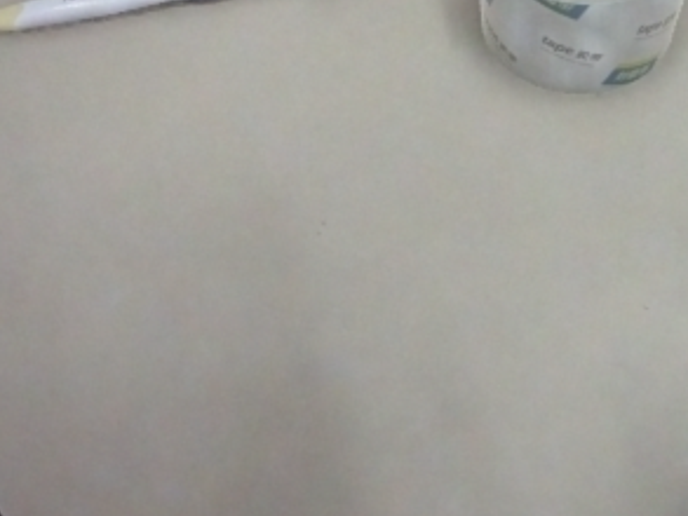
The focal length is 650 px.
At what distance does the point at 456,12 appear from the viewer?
0.29 meters

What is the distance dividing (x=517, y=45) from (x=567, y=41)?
0.03m

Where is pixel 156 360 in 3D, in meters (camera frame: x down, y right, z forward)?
(0.033, -0.062, 0.258)

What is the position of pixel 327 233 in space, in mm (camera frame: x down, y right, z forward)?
(-11, -4, 261)

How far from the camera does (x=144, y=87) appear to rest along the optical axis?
31.0cm

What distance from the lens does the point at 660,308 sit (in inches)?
8.60

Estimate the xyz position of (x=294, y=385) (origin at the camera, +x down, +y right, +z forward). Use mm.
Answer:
(41, -13, 242)

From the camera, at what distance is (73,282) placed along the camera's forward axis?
0.913ft

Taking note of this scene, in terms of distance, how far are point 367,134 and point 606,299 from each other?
0.12 metres

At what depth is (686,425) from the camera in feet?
0.67

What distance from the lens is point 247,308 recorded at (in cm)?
25.7

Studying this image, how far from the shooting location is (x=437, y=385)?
0.753 feet

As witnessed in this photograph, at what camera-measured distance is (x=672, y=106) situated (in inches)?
9.63

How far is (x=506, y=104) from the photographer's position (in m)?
0.26
